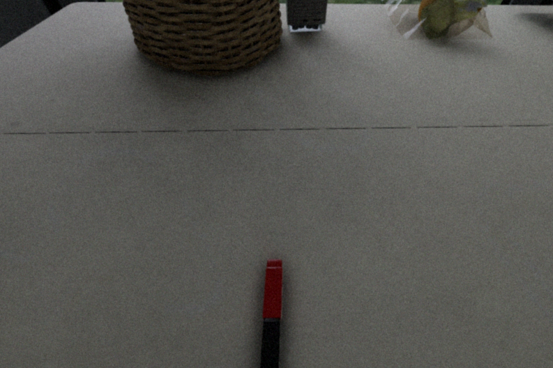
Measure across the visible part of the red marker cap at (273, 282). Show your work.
Actual size ≈ 3.4 cm
Opposite edges: (271, 317), (275, 259)
Size in the image = √((275 − 271)² + (317 − 259)²) = 58 px
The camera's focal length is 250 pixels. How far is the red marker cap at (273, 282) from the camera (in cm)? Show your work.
Distance = focal length × actual size ÷ size in the image = 250 × 3.4 ÷ 58 = 14.7 cm
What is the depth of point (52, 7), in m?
1.136
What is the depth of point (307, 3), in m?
0.388
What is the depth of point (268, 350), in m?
0.133
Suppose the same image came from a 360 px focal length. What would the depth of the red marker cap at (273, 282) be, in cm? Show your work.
Distance = focal length × actual size ÷ size in the image = 360 × 3.4 ÷ 58 = 21.1 cm
